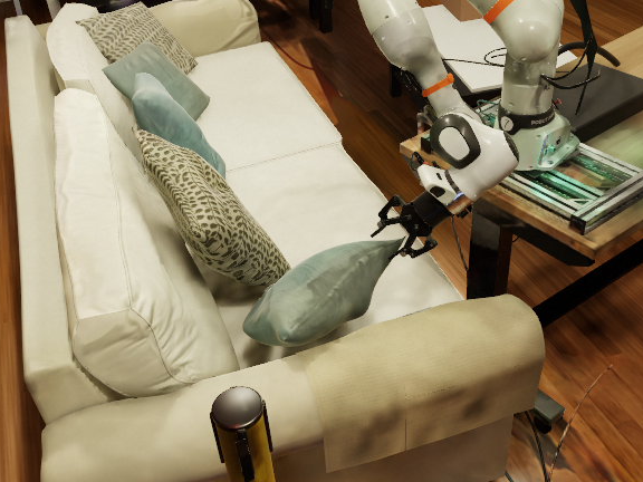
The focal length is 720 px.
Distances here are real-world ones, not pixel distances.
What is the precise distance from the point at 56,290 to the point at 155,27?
168.7 cm

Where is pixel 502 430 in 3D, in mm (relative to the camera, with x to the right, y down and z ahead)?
(451, 472, 1826)

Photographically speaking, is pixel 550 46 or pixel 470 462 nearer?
pixel 550 46

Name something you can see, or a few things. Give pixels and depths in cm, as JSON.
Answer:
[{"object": "patterned leaf pillow", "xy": [205, 205], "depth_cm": 161.9}, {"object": "belt post", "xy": [238, 416], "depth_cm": 91.1}, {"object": "sofa back cushion", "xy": [121, 253], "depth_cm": 145.9}, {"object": "blue pillow", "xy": [335, 287], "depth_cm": 152.8}, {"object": "beige cloth", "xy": [451, 345], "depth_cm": 148.7}]

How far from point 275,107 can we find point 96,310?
1519 millimetres

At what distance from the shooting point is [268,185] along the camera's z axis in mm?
2289

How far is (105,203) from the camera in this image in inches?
65.64

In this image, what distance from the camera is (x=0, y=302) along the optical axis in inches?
105.08

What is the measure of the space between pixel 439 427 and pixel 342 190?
35.04 inches

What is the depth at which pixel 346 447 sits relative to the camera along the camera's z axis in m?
1.477

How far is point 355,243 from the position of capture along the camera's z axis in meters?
1.623

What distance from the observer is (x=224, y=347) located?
1595 mm

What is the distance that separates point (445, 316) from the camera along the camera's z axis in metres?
1.546

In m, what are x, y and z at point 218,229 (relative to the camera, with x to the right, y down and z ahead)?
(-0.229, -0.026, 1.591)

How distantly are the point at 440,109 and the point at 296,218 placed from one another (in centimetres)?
69.4

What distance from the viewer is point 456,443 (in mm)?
1795

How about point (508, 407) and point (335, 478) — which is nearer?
point (508, 407)

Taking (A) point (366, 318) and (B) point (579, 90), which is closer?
(A) point (366, 318)
